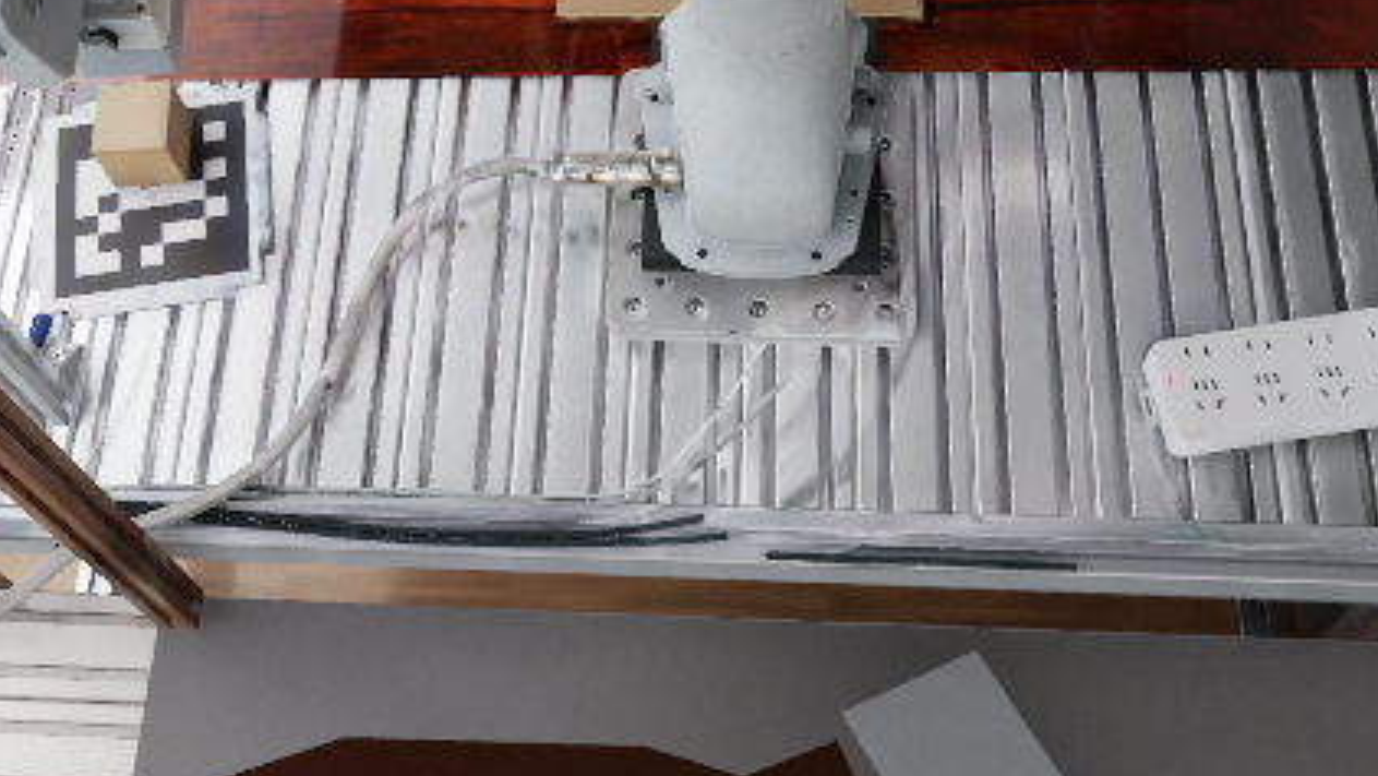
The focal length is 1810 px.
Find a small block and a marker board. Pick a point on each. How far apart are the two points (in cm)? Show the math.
Small block: pixel (158, 155), depth ≈ 135.4 cm
Marker board: pixel (191, 257), depth ≈ 136.5 cm
Offset across the image ≈ 8.0 cm
Depth offset = 136.5 - 135.4 = 1.1 cm
Distance = √(offset across the image² + depth offset²) = √(8.0² + 1.1²) = 8.1 cm
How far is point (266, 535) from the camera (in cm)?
126.0
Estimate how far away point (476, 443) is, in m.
1.279
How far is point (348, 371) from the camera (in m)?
1.314
